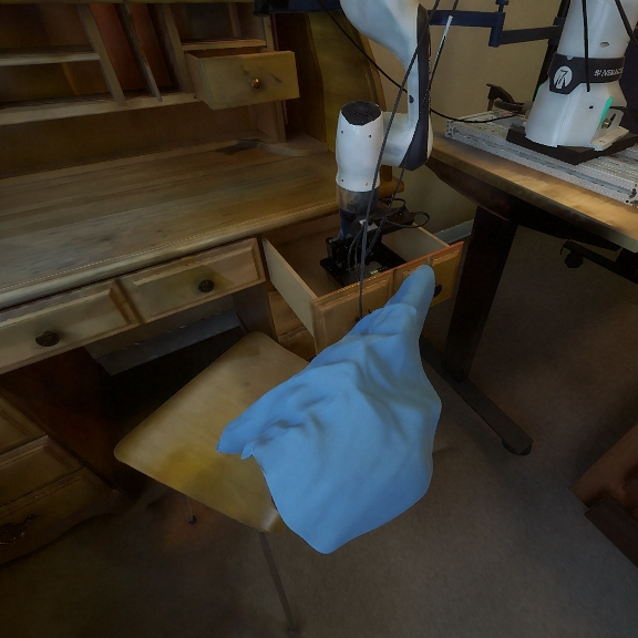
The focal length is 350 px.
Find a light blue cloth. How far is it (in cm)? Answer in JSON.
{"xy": [333, 465], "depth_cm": 30.1}
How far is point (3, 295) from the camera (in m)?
0.549
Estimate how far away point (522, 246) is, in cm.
206.1
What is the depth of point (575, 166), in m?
0.683
